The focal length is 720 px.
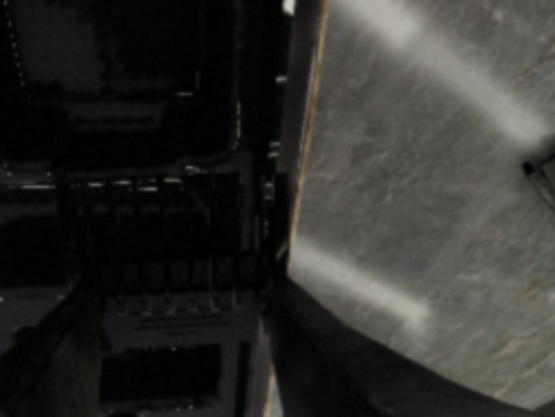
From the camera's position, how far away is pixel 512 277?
0.312 meters

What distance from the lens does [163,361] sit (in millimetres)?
265

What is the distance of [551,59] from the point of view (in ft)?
0.771

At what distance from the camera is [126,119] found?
0.181 meters

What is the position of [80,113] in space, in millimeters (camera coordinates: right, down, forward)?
(-49, -23, 179)

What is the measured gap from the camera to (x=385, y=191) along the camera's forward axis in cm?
26.6

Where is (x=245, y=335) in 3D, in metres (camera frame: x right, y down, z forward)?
(-0.008, 0.030, 0.166)

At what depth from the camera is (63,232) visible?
0.439ft

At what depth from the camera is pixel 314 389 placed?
0.104 m

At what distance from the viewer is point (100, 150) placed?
0.582 feet

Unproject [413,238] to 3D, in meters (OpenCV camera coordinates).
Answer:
(0.052, 0.013, 0.287)

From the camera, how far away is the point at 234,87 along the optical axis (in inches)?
6.35
